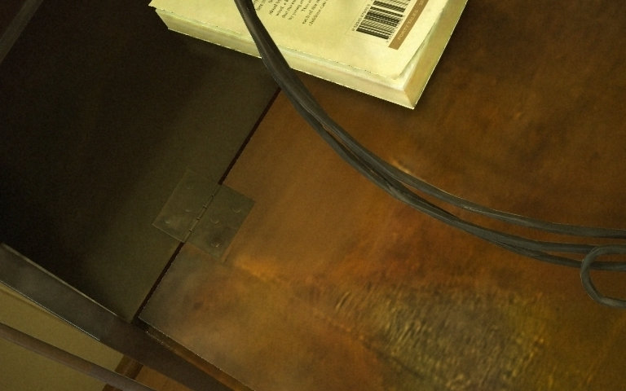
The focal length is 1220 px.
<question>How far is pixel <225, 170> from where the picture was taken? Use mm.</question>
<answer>789</answer>
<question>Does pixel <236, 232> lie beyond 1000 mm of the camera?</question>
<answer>No</answer>
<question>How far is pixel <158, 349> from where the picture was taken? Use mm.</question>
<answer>810</answer>
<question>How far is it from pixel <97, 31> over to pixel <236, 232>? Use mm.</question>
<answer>203</answer>
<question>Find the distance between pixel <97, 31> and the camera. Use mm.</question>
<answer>874</answer>
